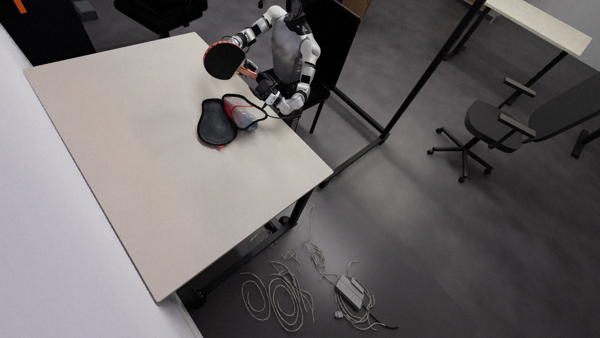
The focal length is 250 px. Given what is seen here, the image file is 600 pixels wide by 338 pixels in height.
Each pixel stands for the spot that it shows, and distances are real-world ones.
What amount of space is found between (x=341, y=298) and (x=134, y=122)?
4.821ft

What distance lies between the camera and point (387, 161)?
2305 mm

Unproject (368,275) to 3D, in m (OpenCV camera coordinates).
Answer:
(0.457, 0.714, 1.706)

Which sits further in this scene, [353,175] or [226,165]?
[353,175]

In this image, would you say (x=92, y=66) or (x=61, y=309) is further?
(x=92, y=66)

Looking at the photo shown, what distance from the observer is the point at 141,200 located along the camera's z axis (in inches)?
35.77

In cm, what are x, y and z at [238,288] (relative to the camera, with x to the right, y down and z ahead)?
(-36.5, 70.6, 150.8)

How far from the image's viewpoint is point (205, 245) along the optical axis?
0.870 m

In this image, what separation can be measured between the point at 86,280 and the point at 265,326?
4.124ft

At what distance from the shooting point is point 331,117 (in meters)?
2.474

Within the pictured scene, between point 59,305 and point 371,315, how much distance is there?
5.381 feet

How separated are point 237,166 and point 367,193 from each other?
4.295 feet

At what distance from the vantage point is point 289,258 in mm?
1663

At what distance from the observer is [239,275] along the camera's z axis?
154.7cm

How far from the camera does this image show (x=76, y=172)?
867mm

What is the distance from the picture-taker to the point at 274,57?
1350 mm

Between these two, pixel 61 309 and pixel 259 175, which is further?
pixel 259 175
